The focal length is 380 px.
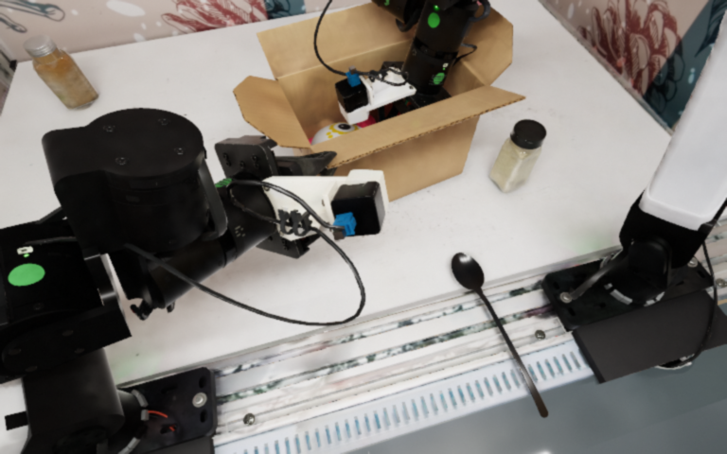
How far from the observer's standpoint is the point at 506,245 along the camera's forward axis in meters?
0.529

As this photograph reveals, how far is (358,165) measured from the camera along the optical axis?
1.537 ft

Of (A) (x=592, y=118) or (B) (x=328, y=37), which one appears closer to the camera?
(B) (x=328, y=37)

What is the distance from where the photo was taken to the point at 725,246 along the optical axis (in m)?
0.522

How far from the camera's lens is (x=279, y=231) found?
304 mm

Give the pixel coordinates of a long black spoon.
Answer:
[464,268]

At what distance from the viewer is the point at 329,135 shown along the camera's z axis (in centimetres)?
52.2

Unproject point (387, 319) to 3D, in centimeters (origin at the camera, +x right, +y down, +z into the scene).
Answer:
(3.0, 11.5, 47.7)

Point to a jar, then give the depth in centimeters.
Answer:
(505, 168), 54.4 centimeters

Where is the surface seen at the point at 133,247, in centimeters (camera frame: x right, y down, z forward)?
(-12.7, 1.1, 21.1)

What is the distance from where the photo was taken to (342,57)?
1.619ft

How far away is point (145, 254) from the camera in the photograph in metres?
0.206

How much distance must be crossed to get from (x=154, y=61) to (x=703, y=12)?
97.0cm

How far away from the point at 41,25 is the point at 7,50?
0.325ft

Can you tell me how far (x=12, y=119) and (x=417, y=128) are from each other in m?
0.749

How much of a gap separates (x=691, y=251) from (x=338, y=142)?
357 mm

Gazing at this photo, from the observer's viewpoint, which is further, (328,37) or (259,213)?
(328,37)

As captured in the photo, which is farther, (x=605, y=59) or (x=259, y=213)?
(x=605, y=59)

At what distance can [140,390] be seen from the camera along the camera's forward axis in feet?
1.361
